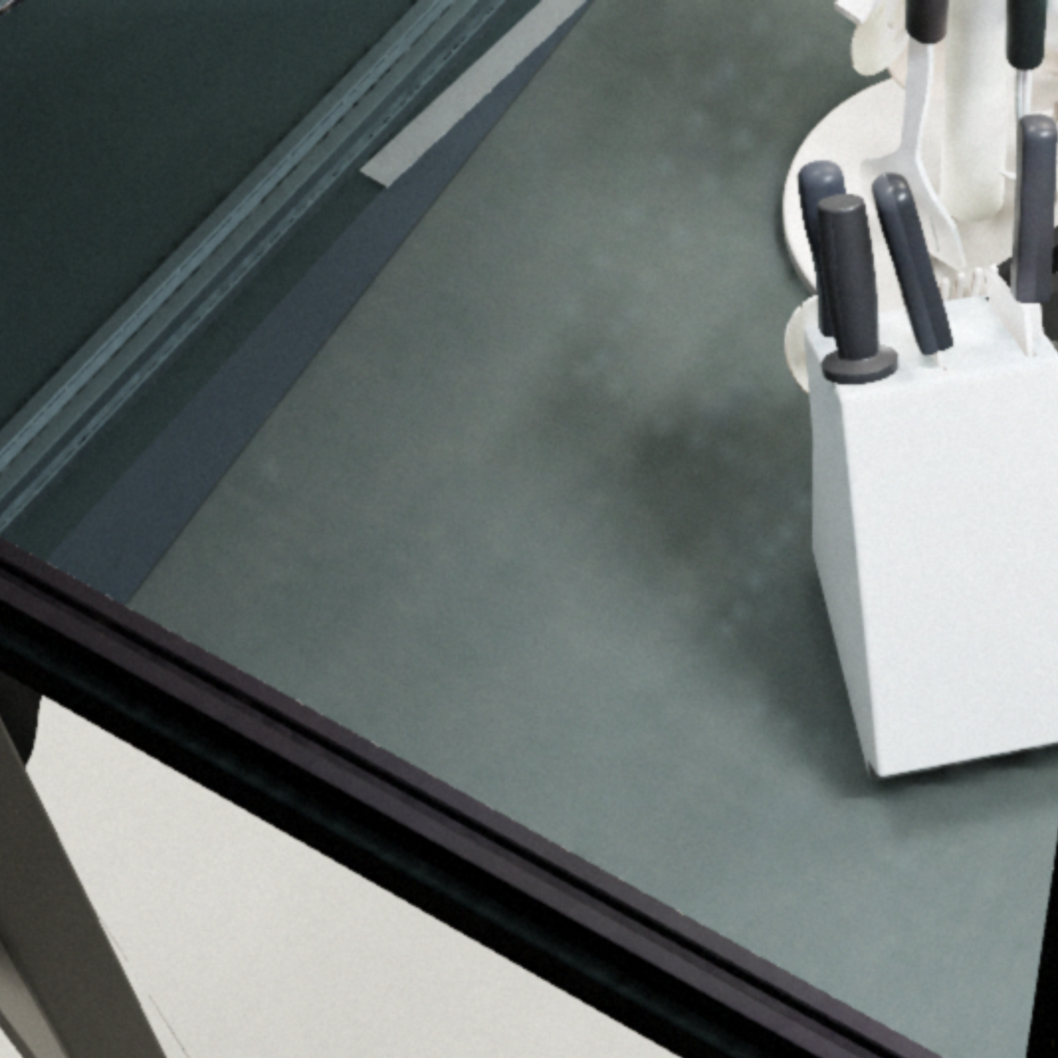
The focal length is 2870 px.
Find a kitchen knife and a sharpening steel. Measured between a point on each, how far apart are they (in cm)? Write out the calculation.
Kitchen knife: pixel (934, 331), depth ≈ 86.2 cm
Sharpening steel: pixel (841, 272), depth ≈ 85.0 cm
Offset in the image plane ≈ 3.2 cm
Depth offset = 86.2 - 85.0 = 1.2 cm
Distance = √(offset in the image plane² + depth offset²) = √(3.2² + 1.2²) = 3.4 cm
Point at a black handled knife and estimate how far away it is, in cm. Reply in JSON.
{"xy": [1013, 300], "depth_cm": 87.9}
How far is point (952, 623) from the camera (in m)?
0.90
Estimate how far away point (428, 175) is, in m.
1.08
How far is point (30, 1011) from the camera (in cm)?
142.2
